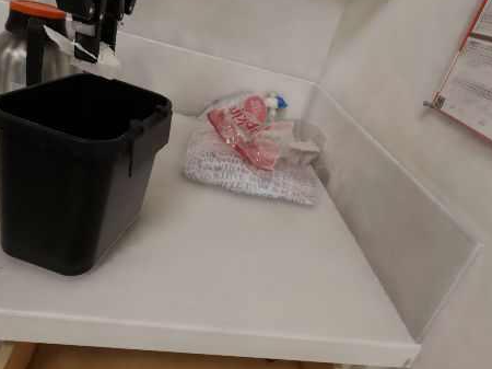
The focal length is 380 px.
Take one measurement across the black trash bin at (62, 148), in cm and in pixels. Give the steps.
Physical size ≈ 23.1 cm
Edge pixels: (77, 73), (94, 265)
Size in the image = √((94 − 77)² + (265 − 73)²) = 193 px
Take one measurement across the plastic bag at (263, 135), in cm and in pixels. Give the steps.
Physical size ≈ 20.6 cm
Edge pixels: (213, 109), (308, 158)
Size in the image = √((308 − 213)² + (158 − 109)²) = 107 px
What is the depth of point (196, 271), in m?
0.459
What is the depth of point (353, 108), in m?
0.740
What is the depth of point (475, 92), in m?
0.448
